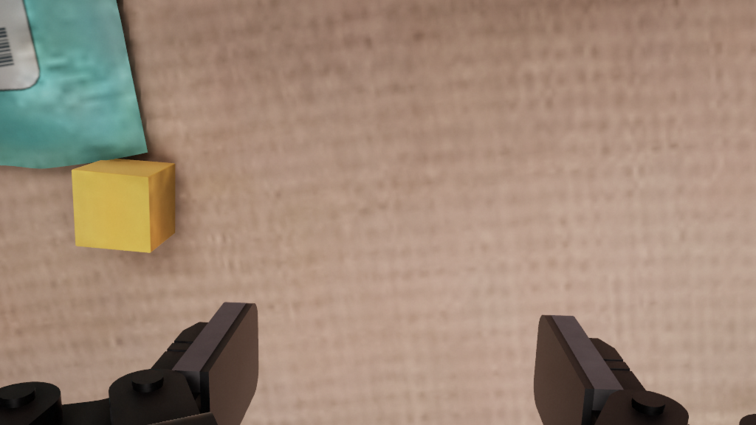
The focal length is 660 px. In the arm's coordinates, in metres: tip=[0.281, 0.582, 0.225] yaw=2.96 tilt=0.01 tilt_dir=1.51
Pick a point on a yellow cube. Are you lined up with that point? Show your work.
Yellow cube: pixel (120, 220)
Where the gripper would land: (401, 193)
Error right in the picture ~ -0.124 m
Error up in the picture ~ -0.008 m
Picture right, in the arm's axes = (cos(yaw), sin(yaw)) = (cos(2.96), sin(2.96)) = (-0.984, 0.181)
Picture up, in the arm's axes = (-sin(yaw), cos(yaw)) = (-0.181, -0.984)
Move = error right * picture right + error up * picture up = -0.124 * (-0.984, 0.181) + (-0.008) * (-0.181, -0.984) = (0.123, -0.015) m
Target = tip + move = (0.281, 0.582) + (0.123, -0.015) = (0.404, 0.567) m
Distance to move = sqrt(0.123**2 + (-0.015)**2) = 0.124 m
Lined up (within 0.02 m)? 0.124 >= 0.02, so no
